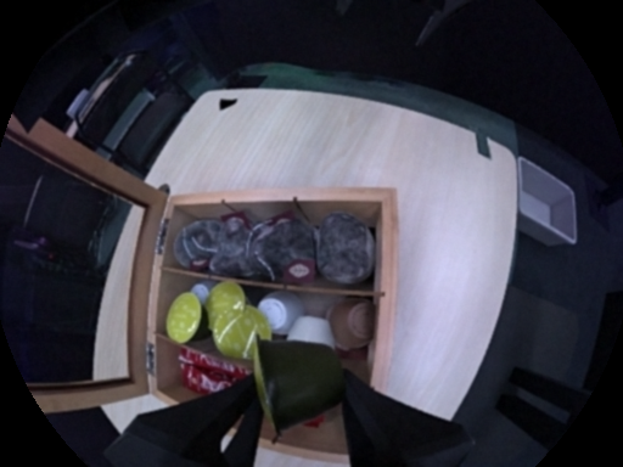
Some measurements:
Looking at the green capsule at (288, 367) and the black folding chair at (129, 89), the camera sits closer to the green capsule.
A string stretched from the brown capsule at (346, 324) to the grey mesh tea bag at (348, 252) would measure 0.06 m.
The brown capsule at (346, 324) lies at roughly 0.16 m from the camera.
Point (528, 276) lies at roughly 0.64 m from the camera.
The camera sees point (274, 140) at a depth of 0.29 m.
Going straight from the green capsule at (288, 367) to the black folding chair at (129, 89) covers 1.03 m.
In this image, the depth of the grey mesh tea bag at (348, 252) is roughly 0.18 m.
